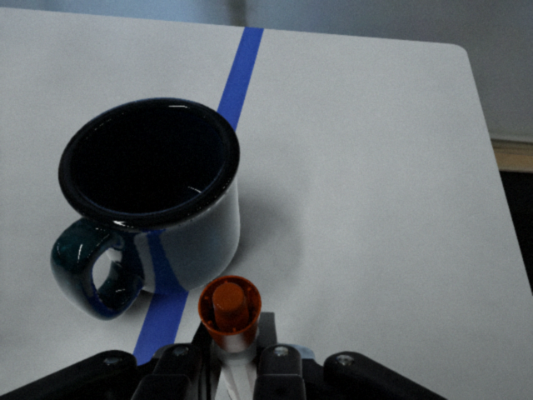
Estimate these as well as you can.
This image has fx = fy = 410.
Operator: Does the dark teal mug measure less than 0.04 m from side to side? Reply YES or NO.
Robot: NO
